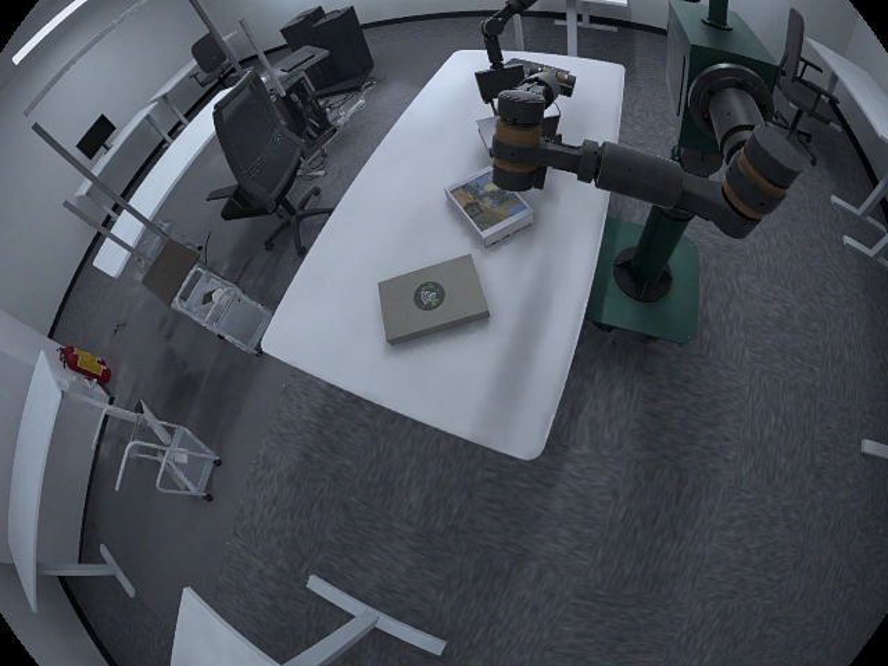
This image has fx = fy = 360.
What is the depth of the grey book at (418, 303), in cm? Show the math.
Actual span ≈ 24.3 cm
Opposite edges: (381, 314), (481, 285)
Span in the image = √((481 − 381)² + (314 − 285)²) = 104 px
Distance = focal length × actual span ÷ span in the image = 360 × 24.3 ÷ 104 = 84.1 cm
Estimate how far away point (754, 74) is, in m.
0.317
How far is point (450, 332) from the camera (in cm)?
82.8
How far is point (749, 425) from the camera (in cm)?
113.9
